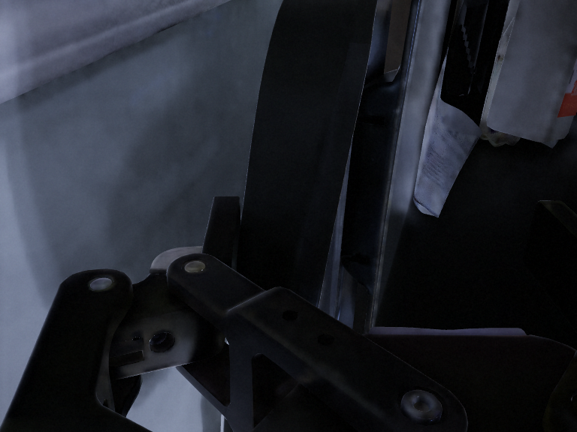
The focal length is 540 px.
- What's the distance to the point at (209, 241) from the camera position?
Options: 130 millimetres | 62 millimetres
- 130 millimetres
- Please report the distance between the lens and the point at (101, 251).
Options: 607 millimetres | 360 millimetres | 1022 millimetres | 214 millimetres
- 360 millimetres
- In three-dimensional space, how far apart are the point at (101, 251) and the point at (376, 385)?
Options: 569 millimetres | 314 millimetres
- 314 millimetres
